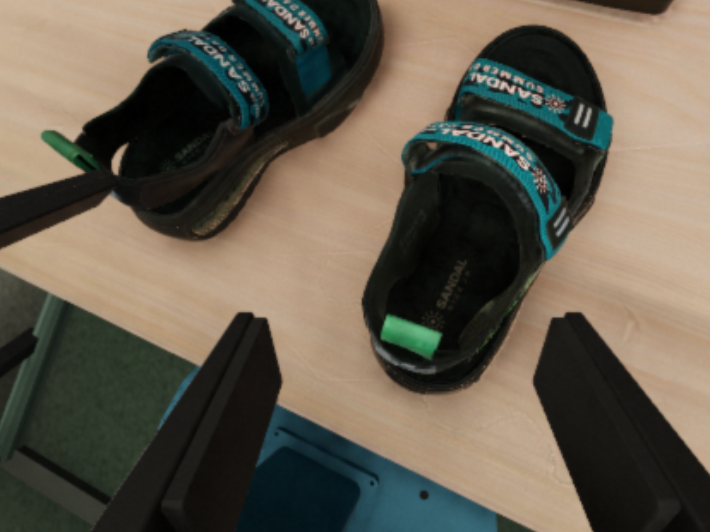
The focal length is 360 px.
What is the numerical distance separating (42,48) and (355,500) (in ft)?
1.878

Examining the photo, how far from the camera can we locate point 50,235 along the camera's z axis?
0.293m

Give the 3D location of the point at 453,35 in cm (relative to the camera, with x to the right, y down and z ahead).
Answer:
(6.2, -13.9, 21.8)

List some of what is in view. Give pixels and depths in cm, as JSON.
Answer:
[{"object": "black sandal", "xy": [515, 182], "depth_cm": 11.9}]

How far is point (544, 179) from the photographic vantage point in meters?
0.121

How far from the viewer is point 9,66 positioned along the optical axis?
31.9cm

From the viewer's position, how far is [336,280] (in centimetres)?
22.6

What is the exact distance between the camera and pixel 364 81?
0.215 metres

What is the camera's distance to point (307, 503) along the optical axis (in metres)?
0.447

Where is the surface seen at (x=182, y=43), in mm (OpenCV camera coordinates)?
(-73, -97, 172)

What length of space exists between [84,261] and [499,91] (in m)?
0.291

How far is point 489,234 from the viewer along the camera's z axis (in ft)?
0.586

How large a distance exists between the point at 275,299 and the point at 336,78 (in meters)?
0.136

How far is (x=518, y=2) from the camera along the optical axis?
208 mm

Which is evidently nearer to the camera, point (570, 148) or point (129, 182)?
point (570, 148)

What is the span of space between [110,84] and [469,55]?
25.4cm

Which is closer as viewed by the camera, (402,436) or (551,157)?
(551,157)

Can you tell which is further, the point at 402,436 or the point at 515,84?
the point at 402,436
